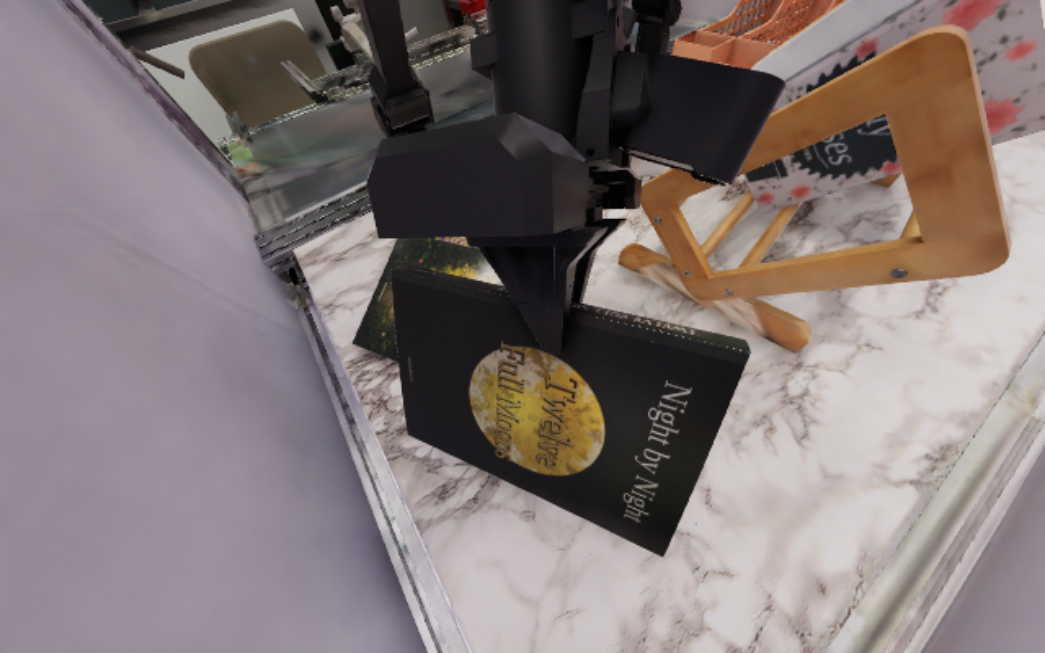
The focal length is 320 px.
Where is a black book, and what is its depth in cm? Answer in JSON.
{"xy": [635, 381], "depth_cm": 16.8}
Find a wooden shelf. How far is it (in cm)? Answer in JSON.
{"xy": [936, 133], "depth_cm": 17.4}
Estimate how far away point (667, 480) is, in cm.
17.9
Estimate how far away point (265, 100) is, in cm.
115.2
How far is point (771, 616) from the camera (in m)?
0.223
